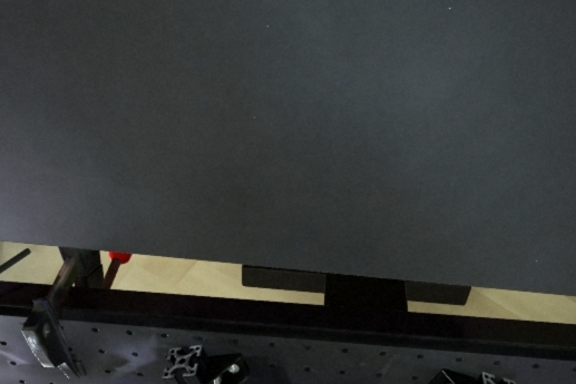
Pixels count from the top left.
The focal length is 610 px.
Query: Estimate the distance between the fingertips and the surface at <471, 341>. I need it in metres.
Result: 0.432 m
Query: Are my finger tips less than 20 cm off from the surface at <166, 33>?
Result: No
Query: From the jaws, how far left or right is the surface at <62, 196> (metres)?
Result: Left 0.145 m
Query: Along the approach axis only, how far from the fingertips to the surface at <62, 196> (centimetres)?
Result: 29.5 cm
